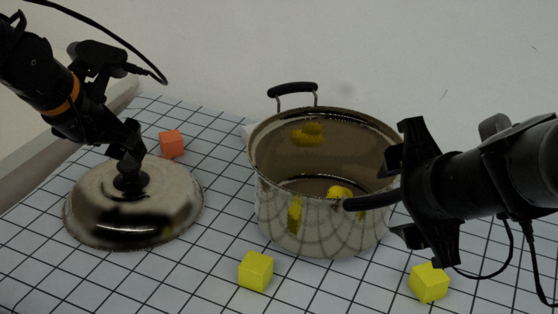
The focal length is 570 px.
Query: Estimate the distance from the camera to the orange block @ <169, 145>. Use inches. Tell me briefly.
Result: It's about 37.2 inches away.
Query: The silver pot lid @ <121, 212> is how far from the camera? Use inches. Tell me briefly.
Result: It's 31.0 inches away.
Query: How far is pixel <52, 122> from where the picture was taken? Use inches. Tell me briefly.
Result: 25.9 inches or so.
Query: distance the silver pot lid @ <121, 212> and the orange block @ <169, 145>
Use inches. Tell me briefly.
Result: Somewhere around 7.4 inches.
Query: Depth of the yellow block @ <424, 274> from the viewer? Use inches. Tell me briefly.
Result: 28.2 inches, roughly.
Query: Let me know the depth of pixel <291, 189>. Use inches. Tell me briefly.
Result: 35.3 inches, roughly.
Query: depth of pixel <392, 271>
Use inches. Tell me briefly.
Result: Estimated at 30.1 inches.
